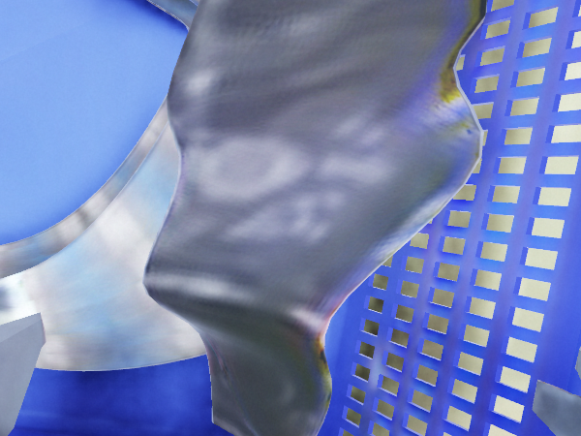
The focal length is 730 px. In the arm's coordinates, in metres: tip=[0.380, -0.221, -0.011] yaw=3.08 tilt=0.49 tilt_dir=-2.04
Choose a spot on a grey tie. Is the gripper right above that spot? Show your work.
Grey tie: at (373, 149)
Going straight down, the gripper lands at: (244, 309)
Error right in the picture ≈ 0.032 m
Error up in the picture ≈ 0.037 m
Picture right, in the arm's axes = (cos(yaw), sin(yaw)) = (cos(3.08), sin(3.08)) = (-0.998, 0.062)
Picture up, in the arm's axes = (-sin(yaw), cos(yaw)) = (-0.062, -0.998)
Move = error right × picture right + error up × picture up = 0.032 × (-0.998, 0.062) + 0.037 × (-0.062, -0.998) = (-0.034, -0.035) m
New position = tip + move = (0.380, -0.221) + (-0.034, -0.035) = (0.346, -0.256) m
Length of the move = √((-0.034)² + (-0.035)²) = 0.049 m
Lined up (within 0.02 m)? 0.049 ≥ 0.02, so no
